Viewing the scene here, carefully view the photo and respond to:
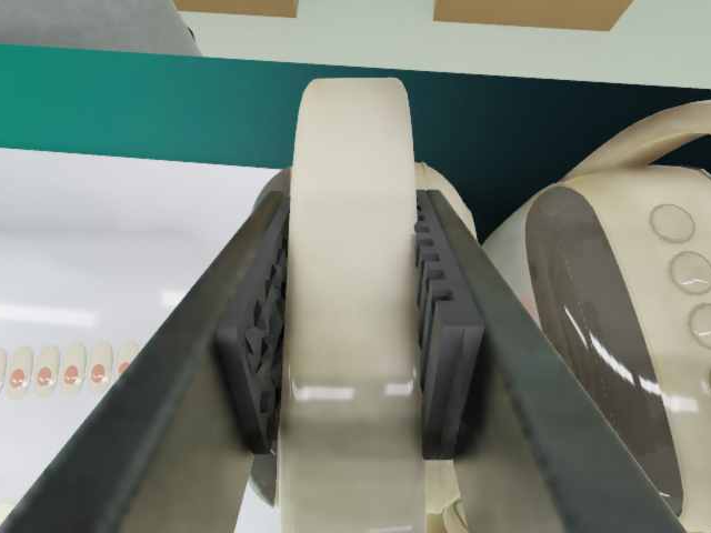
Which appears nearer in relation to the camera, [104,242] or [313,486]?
[313,486]

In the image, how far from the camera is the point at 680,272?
0.089 metres

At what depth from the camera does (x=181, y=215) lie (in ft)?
0.608

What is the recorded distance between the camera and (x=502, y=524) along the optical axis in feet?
0.095

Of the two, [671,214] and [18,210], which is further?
[18,210]

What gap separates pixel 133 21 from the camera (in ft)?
0.938

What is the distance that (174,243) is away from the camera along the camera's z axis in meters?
0.182

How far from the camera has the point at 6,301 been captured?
17.7 cm

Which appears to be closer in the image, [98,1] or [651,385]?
[651,385]

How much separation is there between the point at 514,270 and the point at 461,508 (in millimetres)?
76

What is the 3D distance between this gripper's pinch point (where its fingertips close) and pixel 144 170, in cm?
17.3

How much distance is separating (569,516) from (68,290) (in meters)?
0.223

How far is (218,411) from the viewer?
0.115 ft

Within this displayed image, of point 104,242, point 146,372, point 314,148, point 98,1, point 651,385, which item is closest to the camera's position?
point 146,372

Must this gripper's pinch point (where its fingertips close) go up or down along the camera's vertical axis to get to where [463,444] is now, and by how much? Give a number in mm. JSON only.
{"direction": "down", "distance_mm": 25}

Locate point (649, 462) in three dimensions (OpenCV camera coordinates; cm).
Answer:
(7.1, 4.7, 8.3)

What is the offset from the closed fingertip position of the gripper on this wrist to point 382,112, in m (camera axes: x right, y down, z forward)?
(0.005, -0.022, -0.013)

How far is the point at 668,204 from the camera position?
9.5cm

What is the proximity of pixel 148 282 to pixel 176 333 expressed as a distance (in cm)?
16.9

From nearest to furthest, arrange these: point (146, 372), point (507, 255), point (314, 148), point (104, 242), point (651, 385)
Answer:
point (146, 372) < point (314, 148) < point (651, 385) < point (507, 255) < point (104, 242)

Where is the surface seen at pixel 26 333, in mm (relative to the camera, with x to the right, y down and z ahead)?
(-162, 33, 174)

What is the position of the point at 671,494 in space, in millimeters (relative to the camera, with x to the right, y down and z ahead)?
(75, 54, 81)

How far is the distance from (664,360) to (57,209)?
264mm

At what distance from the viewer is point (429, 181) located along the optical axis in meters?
0.098

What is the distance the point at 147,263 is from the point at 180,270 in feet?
0.059

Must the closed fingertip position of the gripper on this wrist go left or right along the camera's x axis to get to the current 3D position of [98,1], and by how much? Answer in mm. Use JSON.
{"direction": "left", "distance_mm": 188}
